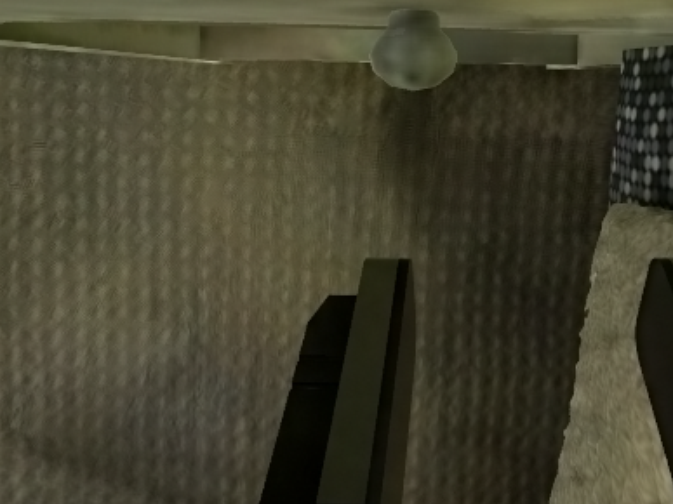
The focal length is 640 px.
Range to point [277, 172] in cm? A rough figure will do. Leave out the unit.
63
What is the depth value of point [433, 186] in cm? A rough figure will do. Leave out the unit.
62
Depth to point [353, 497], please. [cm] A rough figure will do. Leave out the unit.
7
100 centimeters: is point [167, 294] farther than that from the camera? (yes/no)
no
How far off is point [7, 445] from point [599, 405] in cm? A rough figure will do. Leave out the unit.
65
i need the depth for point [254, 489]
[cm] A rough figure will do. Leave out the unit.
72
